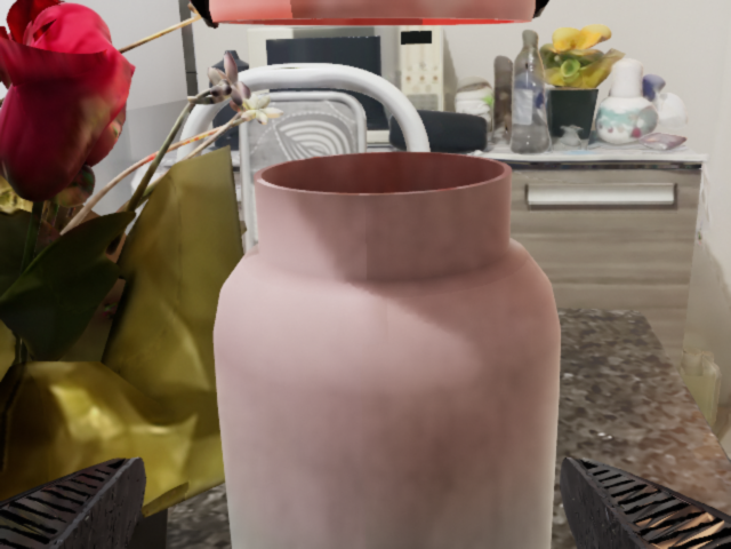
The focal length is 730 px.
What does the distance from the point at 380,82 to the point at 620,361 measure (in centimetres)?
45.3

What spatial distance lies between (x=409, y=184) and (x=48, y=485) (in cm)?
14.2

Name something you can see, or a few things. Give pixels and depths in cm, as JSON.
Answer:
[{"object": "water bottle", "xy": [394, 365], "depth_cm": 17.1}]

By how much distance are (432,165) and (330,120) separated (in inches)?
27.93

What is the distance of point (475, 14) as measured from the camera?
0.157m

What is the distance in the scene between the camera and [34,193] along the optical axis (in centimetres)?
24.9

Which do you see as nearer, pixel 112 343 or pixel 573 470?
pixel 573 470

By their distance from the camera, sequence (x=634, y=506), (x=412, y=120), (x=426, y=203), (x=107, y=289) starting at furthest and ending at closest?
(x=412, y=120) > (x=107, y=289) > (x=426, y=203) > (x=634, y=506)

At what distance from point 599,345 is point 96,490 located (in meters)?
0.618

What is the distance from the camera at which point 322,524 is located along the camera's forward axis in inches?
7.29

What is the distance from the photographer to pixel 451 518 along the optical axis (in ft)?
0.602

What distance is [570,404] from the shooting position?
587mm

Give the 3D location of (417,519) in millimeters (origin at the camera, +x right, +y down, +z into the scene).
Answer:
(13, 61, 181)

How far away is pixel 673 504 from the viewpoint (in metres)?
0.138

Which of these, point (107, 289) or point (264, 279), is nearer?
point (264, 279)

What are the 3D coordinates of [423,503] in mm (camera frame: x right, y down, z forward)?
(14, 56, 180)

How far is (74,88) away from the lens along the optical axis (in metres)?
0.237

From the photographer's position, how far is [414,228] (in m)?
0.175
